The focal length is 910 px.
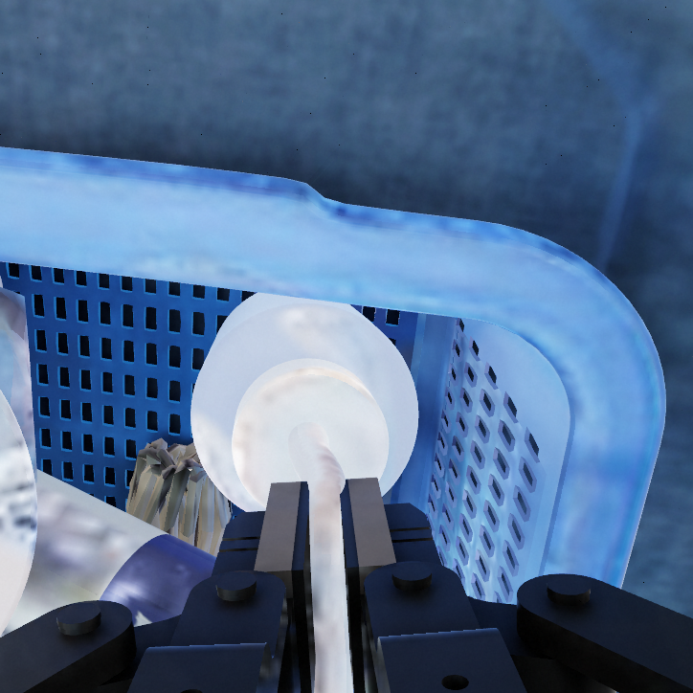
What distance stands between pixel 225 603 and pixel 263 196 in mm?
78

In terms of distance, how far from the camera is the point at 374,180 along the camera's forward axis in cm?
26.3

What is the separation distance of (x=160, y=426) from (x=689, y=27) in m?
0.192

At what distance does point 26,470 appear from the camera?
18.1 centimetres

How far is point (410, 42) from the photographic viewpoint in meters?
0.247

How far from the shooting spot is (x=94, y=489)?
0.311 metres

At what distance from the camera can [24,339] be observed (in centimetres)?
22.3

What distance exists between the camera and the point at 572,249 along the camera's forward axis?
0.264 meters

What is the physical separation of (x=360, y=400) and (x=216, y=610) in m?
0.074

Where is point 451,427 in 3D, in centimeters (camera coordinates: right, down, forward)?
(3.1, 2.4, 26.5)

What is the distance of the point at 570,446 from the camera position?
174 mm

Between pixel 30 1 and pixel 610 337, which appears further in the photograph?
pixel 30 1

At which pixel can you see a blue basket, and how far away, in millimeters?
(162, 230), 165 millimeters

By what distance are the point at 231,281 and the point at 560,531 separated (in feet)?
0.268

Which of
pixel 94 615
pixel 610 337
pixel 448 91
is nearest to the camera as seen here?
pixel 94 615

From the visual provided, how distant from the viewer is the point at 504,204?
10.29 inches

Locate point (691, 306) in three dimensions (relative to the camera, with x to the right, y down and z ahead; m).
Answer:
(0.100, -0.011, 0.267)
